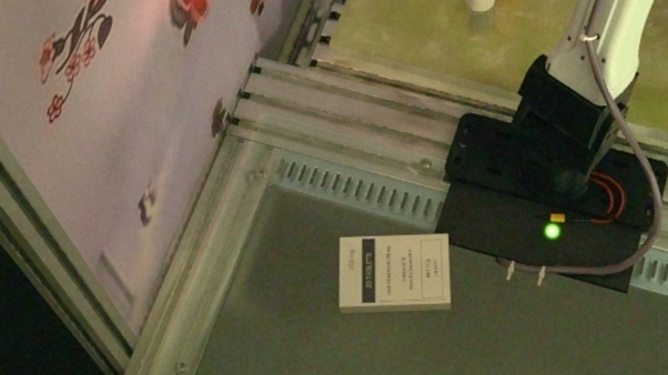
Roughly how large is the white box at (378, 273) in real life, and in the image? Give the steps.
Physical span ≈ 9.7 cm
Opposite edges: (339, 275), (449, 271)
Span in the image = sqrt((449 - 339)^2 + (275 - 271)^2) = 110 px
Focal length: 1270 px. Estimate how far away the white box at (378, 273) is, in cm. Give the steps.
Distance from the camera = focal length * physical span / span in the image = 1270 * 9.7 / 110 = 112.0 cm
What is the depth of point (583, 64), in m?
1.028
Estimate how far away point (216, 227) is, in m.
1.173
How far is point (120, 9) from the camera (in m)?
0.929
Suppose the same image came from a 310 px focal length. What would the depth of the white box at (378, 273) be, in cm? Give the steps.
Distance from the camera = focal length * physical span / span in the image = 310 * 9.7 / 110 = 27.3 cm
